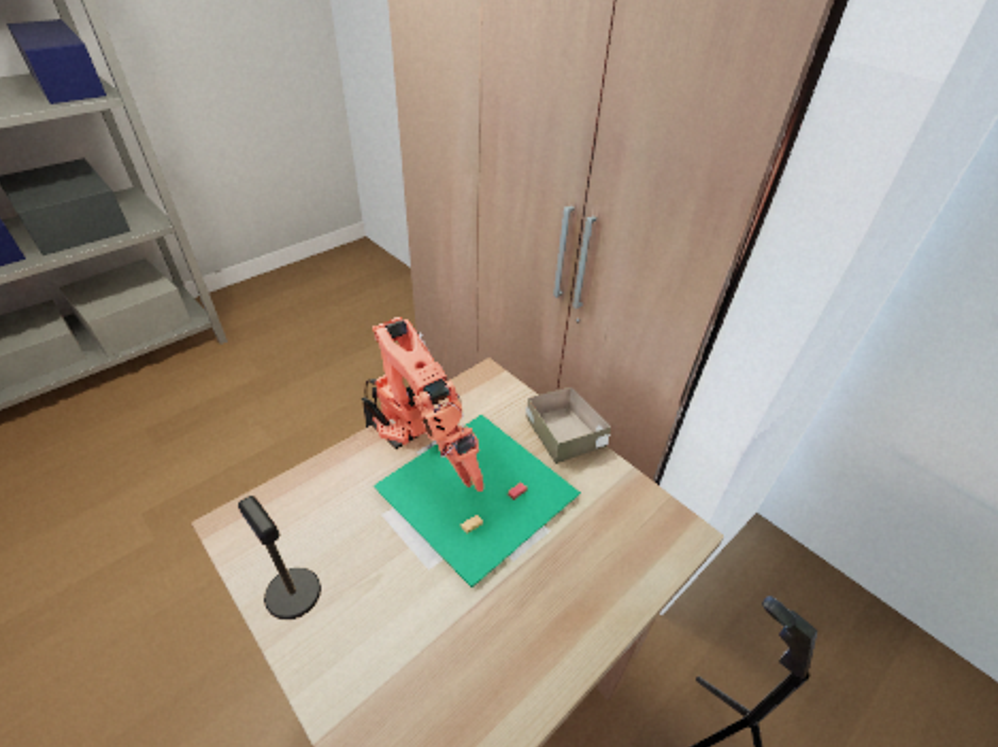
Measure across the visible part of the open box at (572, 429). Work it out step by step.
Actual size ~ 14.0 cm
Edge pixels: (549, 392), (587, 453)
Size in pixels = sqrt((587 - 549)**2 + (453 - 392)**2) = 72 px
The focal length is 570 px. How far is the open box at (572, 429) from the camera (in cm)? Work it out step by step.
Depth = focal length * actual size / size in pixels = 570 * 14.0 / 72 = 110.8 cm
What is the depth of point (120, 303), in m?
2.088
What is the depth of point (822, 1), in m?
0.678
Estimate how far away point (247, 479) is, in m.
1.882
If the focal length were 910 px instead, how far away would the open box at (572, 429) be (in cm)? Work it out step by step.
Depth = focal length * actual size / size in pixels = 910 * 14.0 / 72 = 176.9 cm
